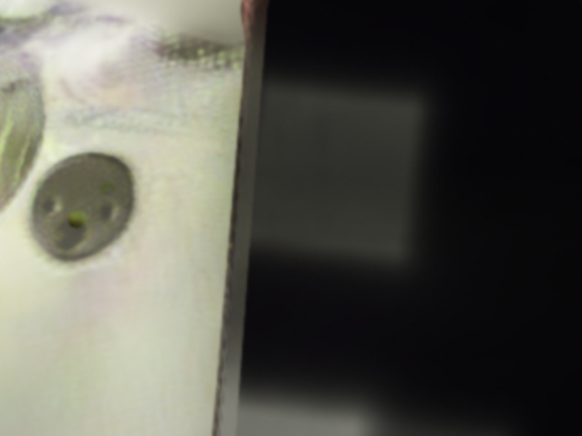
If I drew a straight line from the black phone near column 499, row 264 to pixel column 468, row 416, how long would it be?
28 mm

What distance is the black phone near column 499, row 264 from the camera at?
128 mm

Please report the distance between the lens and pixel column 443, row 20.
144 mm

Tell me how far into the scene pixel column 412, row 193 sits, measured from the camera.
135 mm

how far is pixel column 504, row 199 from pixel column 412, row 193 in real life
18 mm

How far is it from pixel column 443, row 20 over to pixel column 300, row 390?
81 mm

Which of pixel column 7, row 169 and pixel column 504, row 199 is at the greater distance from the camera?
Pixel column 7, row 169

how far away is pixel column 576, row 405 from the camera in this shot
120 mm

